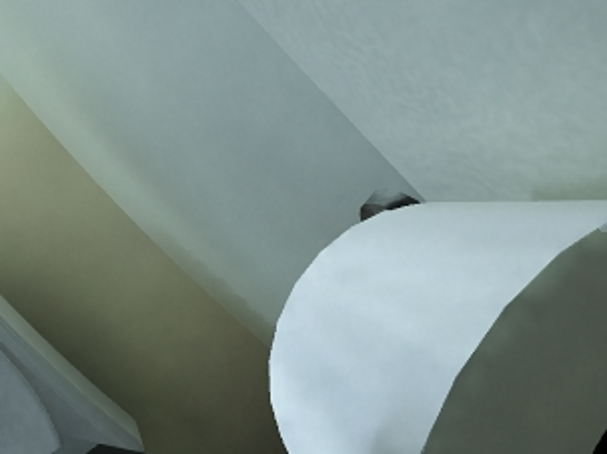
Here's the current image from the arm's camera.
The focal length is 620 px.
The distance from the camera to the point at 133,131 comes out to 20.5 in.
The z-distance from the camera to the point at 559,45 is 5.2 in.
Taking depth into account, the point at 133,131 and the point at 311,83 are 12.8 in apart.
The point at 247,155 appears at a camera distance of 13.9 in.
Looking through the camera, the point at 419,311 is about 4.0 in away.
